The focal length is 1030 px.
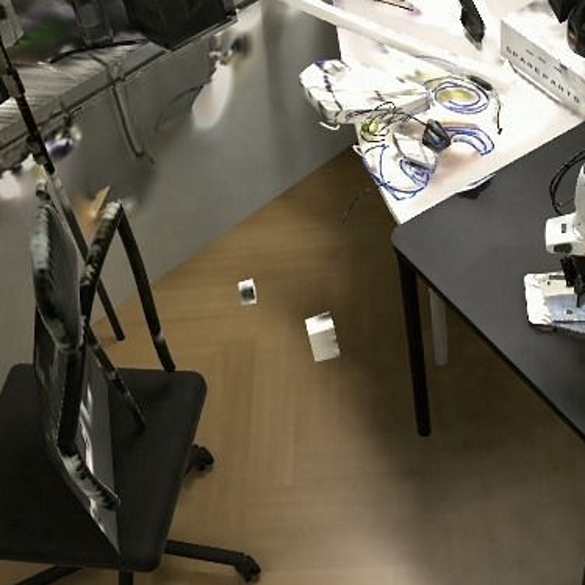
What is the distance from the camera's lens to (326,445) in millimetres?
2730

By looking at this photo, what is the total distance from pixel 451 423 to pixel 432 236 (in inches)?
28.95

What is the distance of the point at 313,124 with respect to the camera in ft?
10.895

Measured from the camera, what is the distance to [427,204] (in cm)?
225.1

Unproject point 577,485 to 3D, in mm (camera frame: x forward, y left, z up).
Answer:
(2534, -709, -480)

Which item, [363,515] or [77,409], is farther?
[363,515]

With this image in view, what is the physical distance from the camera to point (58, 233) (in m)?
1.771

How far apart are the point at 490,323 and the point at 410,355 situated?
0.481 metres

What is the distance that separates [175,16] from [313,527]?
1323 mm

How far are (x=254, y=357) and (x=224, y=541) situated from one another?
58.2 cm

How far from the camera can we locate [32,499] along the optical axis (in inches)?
85.27

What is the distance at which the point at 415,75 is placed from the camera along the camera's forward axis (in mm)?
2547

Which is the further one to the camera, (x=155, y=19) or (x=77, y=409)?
(x=155, y=19)

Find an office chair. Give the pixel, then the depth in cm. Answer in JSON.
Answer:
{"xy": [52, 455], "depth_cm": 174.7}

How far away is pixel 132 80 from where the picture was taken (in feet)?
9.071

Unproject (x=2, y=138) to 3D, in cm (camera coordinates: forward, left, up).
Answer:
(258.6, 71.6, 38.0)

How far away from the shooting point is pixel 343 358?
2.909 metres

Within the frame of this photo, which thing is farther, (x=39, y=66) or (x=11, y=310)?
(x=11, y=310)
